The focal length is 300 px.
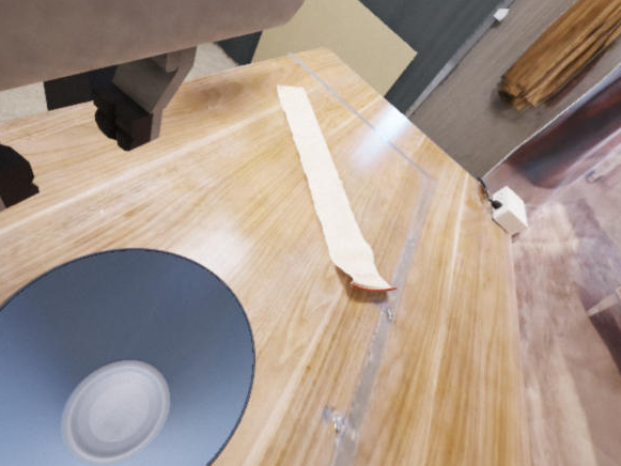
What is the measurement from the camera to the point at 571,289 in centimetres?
51.6

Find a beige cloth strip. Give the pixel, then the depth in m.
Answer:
[354, 252], 0.442 m

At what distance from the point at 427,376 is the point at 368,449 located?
135mm

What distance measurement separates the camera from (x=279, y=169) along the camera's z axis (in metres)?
0.471

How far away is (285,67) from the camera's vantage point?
2.227ft

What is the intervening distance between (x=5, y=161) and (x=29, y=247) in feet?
0.764

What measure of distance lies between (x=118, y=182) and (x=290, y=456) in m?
0.325

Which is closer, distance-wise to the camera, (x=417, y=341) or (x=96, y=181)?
(x=96, y=181)

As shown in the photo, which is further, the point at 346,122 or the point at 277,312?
the point at 346,122

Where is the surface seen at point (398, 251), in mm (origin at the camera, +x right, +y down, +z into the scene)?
(149, 32, 510)

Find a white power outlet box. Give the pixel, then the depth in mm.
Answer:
[502, 212], 777 mm

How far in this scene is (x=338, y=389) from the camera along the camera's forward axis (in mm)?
318

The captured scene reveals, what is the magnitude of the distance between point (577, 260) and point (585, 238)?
50 mm

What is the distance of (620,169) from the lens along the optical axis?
0.600 meters

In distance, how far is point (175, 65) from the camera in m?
0.101

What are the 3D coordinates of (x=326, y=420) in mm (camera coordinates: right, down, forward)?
(16, 188, 294)

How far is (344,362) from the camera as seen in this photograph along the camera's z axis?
34.0cm

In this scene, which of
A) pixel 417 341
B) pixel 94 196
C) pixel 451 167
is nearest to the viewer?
pixel 94 196

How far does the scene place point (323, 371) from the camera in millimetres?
321
